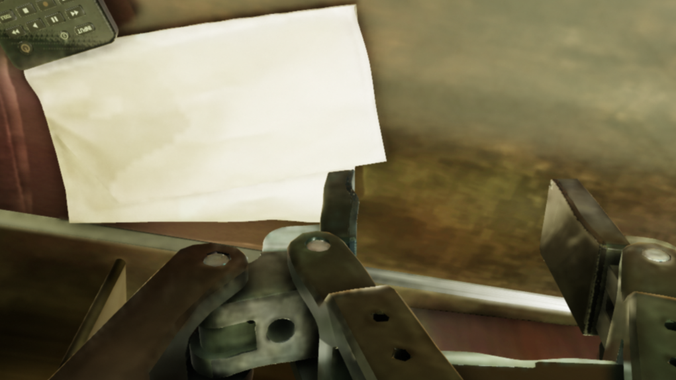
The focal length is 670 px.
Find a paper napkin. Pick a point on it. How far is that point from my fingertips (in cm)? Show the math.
Where the fingertips would meet: at (447, 205), depth: about 17.4 cm
Paper napkin: at (211, 113), depth: about 34.7 cm
Forward = object depth - fingertip depth = 34.7 - 17.4 = 17.3 cm
Right of the fingertips: about -9.6 cm
Down from the fingertips: about -4.1 cm
Total distance = sqrt(forward^2 + right^2 + down^2) = sqrt(17.3^2 + (-9.6)^2 + (-4.1)^2) = 20.2 cm
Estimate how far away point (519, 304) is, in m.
0.406
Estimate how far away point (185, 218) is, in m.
0.384
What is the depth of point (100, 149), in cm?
36.1
